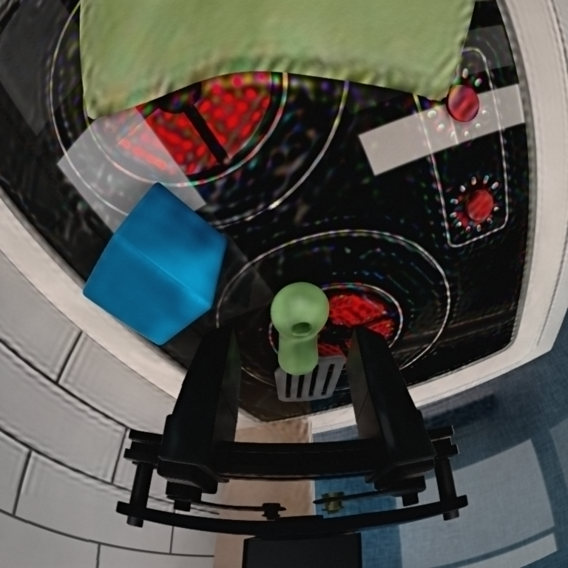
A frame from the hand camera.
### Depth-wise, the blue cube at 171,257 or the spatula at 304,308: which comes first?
the blue cube

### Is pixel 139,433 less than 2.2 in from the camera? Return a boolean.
false

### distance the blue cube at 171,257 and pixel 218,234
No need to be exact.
1 in

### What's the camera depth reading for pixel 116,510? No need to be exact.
2 in

